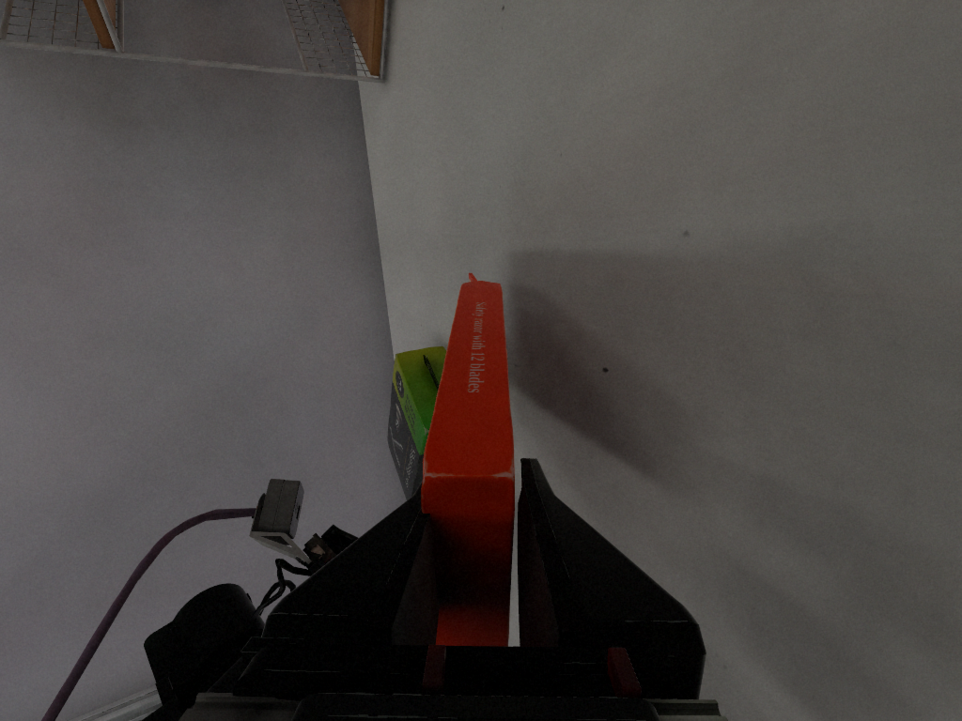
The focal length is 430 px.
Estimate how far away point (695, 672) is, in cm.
7.6
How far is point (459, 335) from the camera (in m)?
0.186
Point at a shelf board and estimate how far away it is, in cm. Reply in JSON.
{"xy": [367, 23], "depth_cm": 45.2}
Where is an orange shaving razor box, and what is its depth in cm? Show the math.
Pixel: (457, 471)
Edge pixels: (422, 460), (513, 460)
Apparent span = 513 - 422 = 91 px
Actual span ≈ 2.4 cm
Depth = focal length · actual span / apparent span = 430 · 2.4 / 91 = 11.3 cm
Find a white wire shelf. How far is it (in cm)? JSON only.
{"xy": [7, 15], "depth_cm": 36.8}
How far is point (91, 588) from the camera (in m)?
0.618
